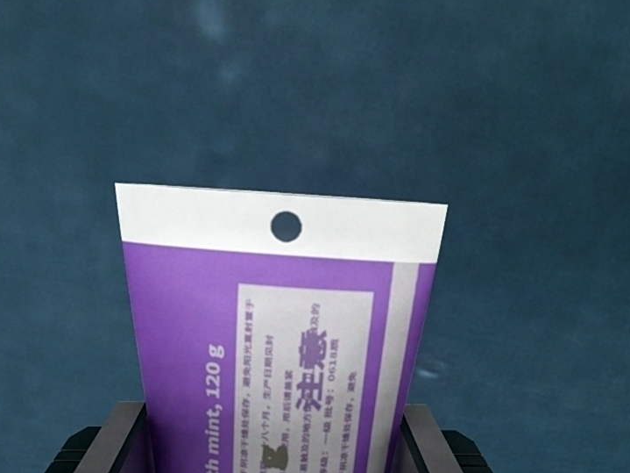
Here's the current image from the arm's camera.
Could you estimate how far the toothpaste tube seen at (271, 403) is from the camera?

Roughly 0.128 meters

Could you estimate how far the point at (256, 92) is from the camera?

Roughly 0.298 meters

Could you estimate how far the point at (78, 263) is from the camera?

Roughly 0.322 meters

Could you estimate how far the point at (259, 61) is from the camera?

Roughly 0.293 meters

